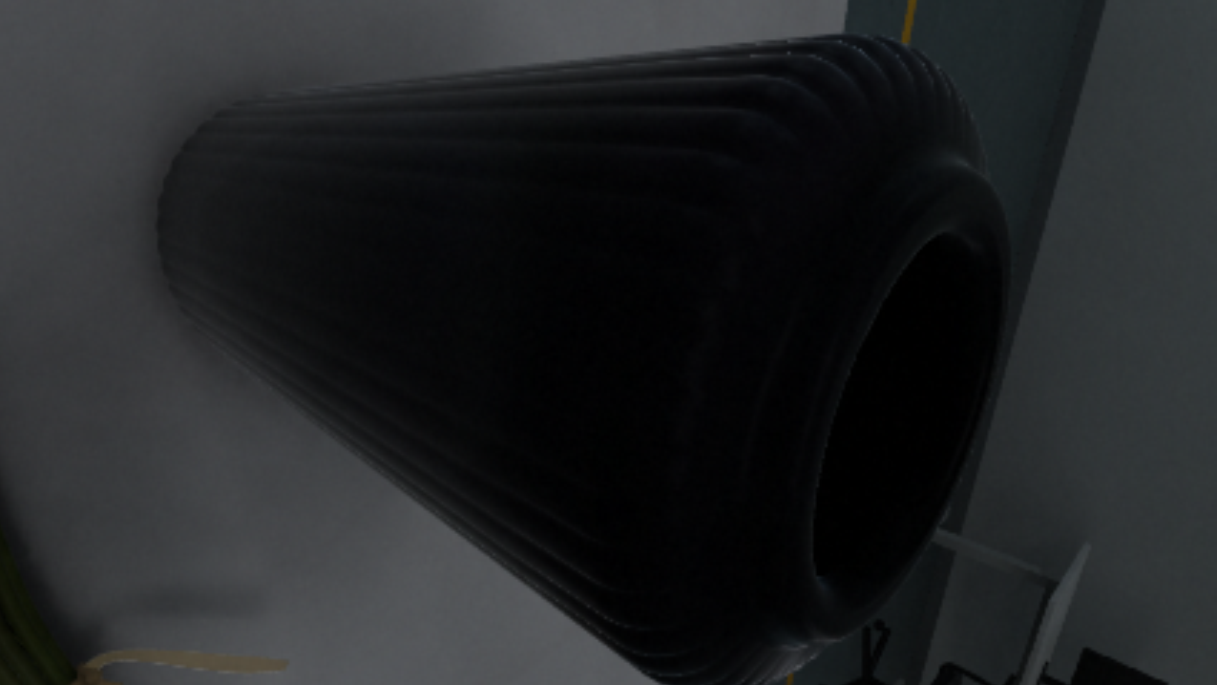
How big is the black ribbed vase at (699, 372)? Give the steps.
Physical size ≈ 12.3 cm
Endpoints: (300, 413), (1001, 342)
Size in pixels = √((1001 - 300)² + (413 - 342)²) = 705 px
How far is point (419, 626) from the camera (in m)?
0.286
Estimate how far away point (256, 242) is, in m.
0.123
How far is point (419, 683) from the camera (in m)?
0.296
